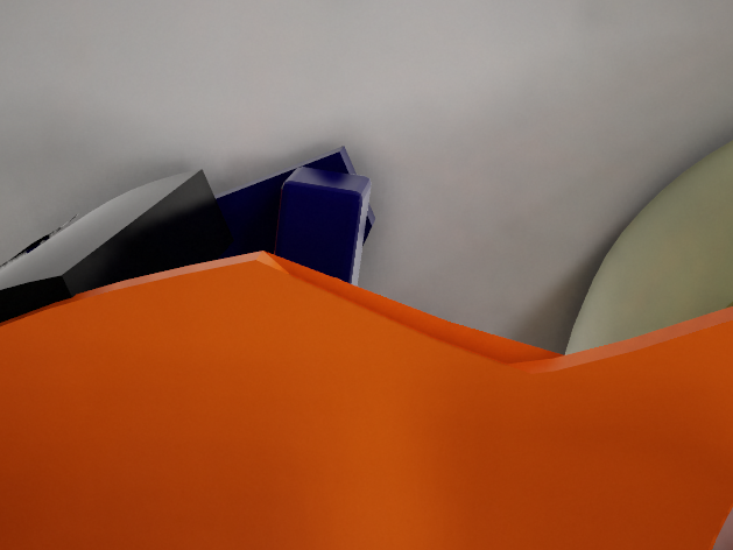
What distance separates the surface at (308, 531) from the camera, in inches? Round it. about 4 inches
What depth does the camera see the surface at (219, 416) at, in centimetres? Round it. about 10 centimetres
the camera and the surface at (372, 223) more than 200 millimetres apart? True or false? false
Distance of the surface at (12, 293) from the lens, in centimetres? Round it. about 10 centimetres
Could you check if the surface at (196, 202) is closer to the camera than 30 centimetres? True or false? true
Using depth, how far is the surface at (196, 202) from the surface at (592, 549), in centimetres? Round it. about 7 centimetres
